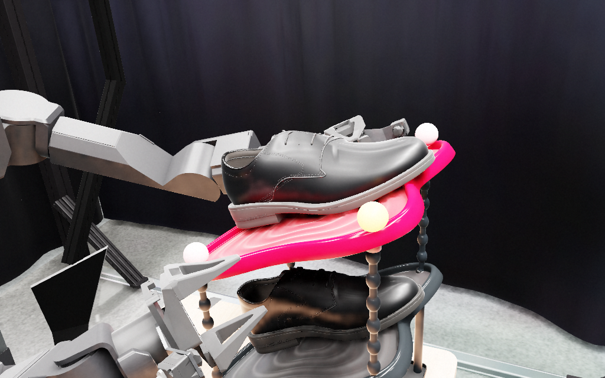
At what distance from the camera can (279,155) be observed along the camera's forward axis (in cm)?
65.8

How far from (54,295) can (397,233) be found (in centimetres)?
158.7

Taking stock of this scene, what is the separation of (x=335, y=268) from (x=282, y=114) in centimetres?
74.2

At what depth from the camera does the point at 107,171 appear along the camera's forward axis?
105.6 centimetres

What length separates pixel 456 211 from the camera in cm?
202.9

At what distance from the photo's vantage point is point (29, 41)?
2.098m

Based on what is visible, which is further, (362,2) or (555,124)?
(362,2)

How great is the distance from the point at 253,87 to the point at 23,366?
5.835 ft

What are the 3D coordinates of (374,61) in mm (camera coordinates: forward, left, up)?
(1943, -265, 468)

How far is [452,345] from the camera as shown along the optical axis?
6.343 feet

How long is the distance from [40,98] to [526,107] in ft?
4.693

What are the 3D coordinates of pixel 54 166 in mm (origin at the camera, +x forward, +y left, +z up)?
(2279, 1064, 95)

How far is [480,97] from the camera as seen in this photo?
5.966ft

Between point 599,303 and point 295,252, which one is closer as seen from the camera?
point 295,252

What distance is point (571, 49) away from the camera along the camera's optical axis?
158.5cm

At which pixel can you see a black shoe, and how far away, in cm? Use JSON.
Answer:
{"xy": [278, 177], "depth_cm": 65.9}

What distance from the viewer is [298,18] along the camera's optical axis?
201.9 cm

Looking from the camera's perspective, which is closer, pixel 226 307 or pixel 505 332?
pixel 226 307
